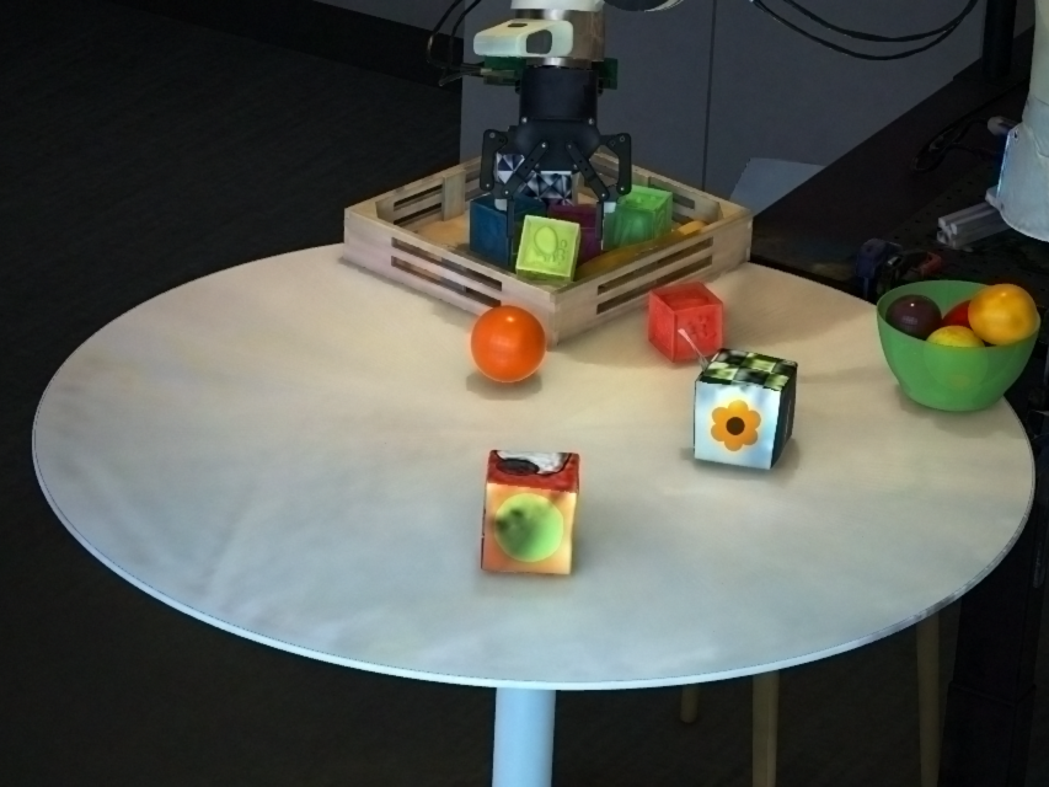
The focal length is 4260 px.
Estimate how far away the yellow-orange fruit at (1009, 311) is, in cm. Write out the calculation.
Actual size: about 6.2 cm
Endpoints: (970, 324), (1034, 303)
Size in pixels = sqrt((1034 - 970)^2 + (324 - 303)^2) = 67 px
Depth = focal length * actual size / size in pixels = 4260 * 6.2 / 67 = 394.2 cm
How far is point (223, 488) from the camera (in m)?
3.786
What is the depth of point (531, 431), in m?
3.917
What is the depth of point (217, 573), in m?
3.644
